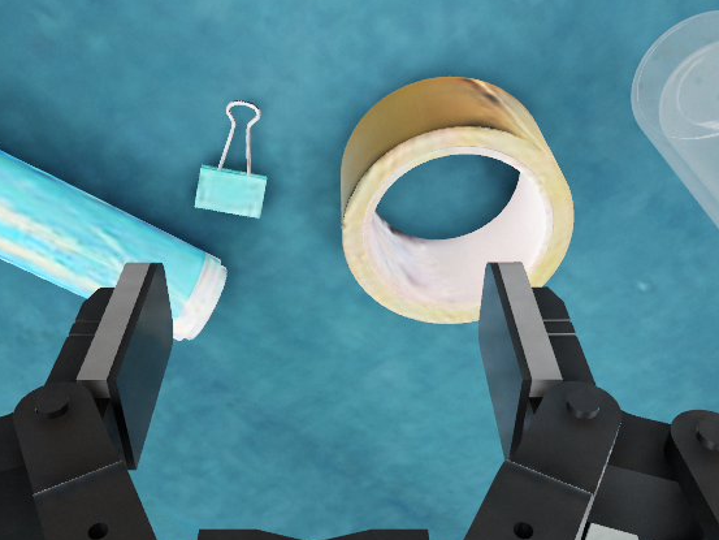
Query: Ranking the tape roll near 407,126 and the teal binder clip near 233,191 by distance from the camera, which comes out farther?
Result: The teal binder clip.
Query: Of the point at 86,345 and the point at 311,52, which lies nearer to the camera?
Result: The point at 86,345.
Query: Looking at this photo, what's the depth of the point at 9,233 (centimetres)?
Result: Approx. 34.7 centimeters.
